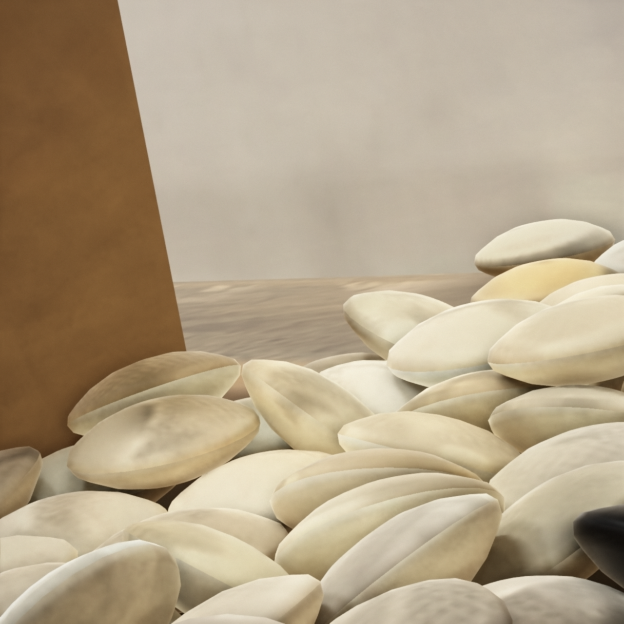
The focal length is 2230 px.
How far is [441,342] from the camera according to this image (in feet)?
1.73

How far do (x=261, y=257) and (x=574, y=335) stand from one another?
46.5 centimetres

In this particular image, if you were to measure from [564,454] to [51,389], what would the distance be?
0.564 feet

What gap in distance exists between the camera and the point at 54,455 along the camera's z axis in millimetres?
536

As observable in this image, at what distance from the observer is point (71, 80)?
0.57 m

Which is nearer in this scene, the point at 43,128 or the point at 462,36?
the point at 43,128

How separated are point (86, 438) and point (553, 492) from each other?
0.14 meters

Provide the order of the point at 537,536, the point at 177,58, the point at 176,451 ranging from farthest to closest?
the point at 177,58 > the point at 176,451 > the point at 537,536

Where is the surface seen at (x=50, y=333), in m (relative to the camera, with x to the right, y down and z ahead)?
(-0.066, 0.006, 0.566)

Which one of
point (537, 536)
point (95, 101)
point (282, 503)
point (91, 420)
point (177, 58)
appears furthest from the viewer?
point (177, 58)

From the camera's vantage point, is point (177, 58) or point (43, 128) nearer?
point (43, 128)

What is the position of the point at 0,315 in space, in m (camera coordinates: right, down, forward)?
(-0.078, 0.001, 0.555)

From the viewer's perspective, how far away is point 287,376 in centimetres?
50.6

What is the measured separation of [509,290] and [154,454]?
0.689ft

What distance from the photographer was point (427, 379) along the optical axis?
1.726 feet

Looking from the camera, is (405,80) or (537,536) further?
(405,80)

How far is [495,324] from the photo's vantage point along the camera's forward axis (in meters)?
0.53

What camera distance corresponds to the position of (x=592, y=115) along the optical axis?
2.585 ft

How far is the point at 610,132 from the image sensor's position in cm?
78.4

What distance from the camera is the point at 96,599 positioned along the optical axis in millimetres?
357

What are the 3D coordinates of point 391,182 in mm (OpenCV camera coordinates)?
(31, -51, 868)

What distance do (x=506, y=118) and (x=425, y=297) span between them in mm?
242

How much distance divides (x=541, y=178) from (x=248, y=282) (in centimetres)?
15.9
